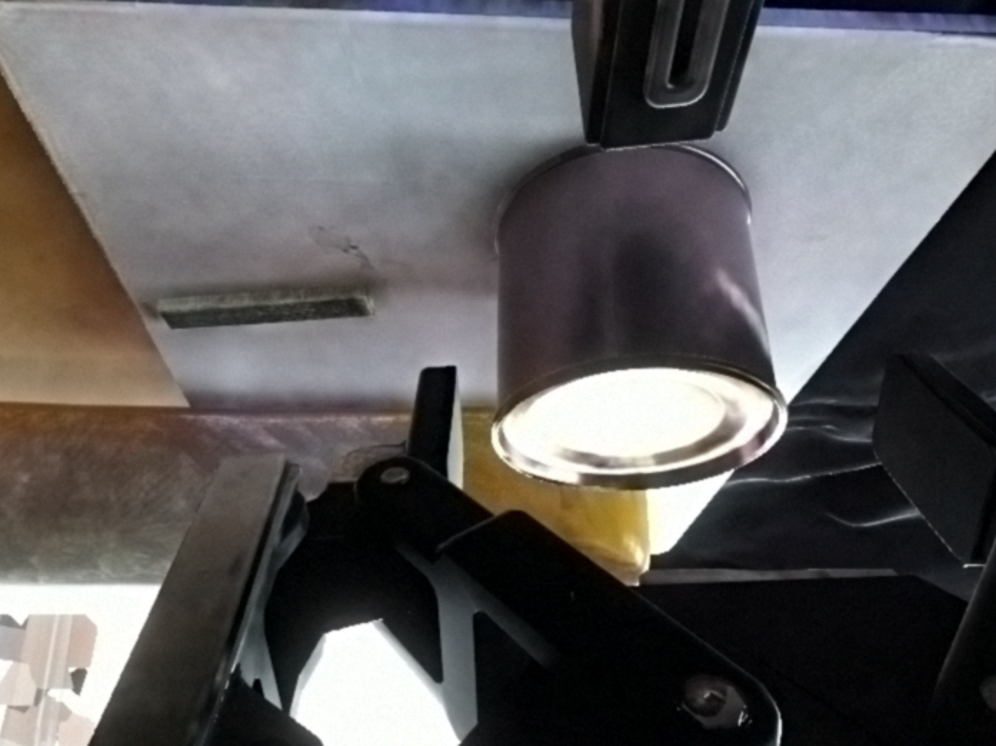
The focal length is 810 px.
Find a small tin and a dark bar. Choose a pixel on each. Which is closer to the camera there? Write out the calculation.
Small tin: at (595, 376), depth: about 15.1 cm
Dark bar: at (352, 302), depth: about 21.3 cm
Comparison: 15.1 < 21.3
Closer: small tin
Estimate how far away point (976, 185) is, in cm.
20.1
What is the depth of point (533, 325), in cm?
15.8
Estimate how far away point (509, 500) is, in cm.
24.5
